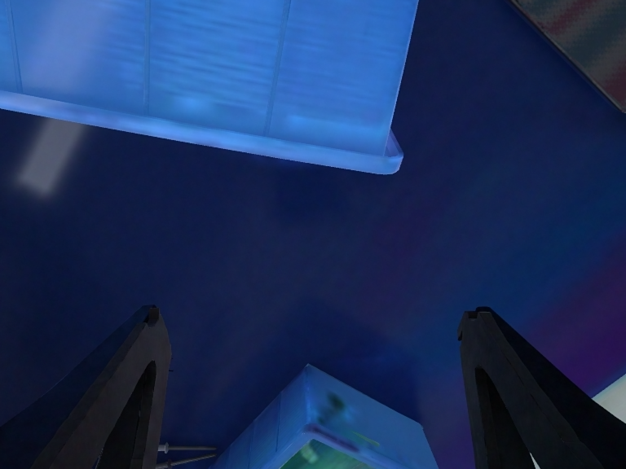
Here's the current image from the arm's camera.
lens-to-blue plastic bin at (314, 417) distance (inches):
9.0
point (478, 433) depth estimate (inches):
4.2
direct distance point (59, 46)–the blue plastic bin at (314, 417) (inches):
7.4
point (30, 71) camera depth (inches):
4.1
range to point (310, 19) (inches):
3.9
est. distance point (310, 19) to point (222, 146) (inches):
1.3
